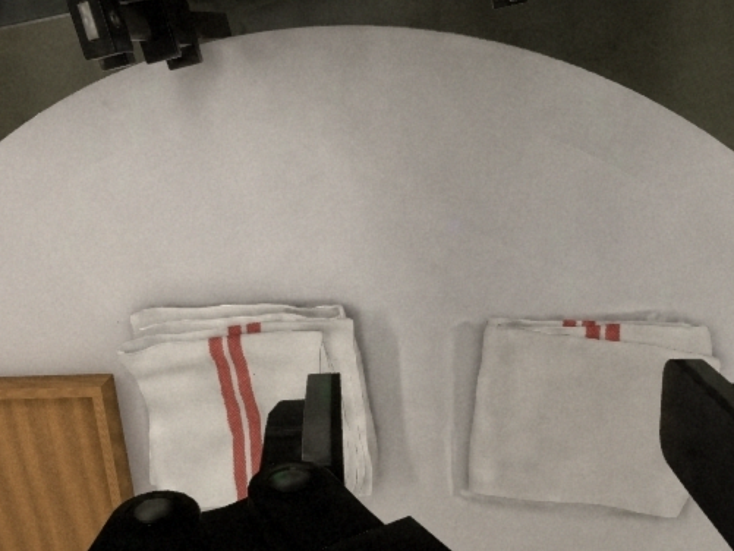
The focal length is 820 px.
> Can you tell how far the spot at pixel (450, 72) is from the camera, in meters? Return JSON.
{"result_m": 0.555}
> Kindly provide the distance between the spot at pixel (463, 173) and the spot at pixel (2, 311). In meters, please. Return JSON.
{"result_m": 0.372}
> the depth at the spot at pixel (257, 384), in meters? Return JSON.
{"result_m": 0.607}
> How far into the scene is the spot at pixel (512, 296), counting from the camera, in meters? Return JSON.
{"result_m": 0.600}
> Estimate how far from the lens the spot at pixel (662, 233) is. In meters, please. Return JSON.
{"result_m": 0.576}
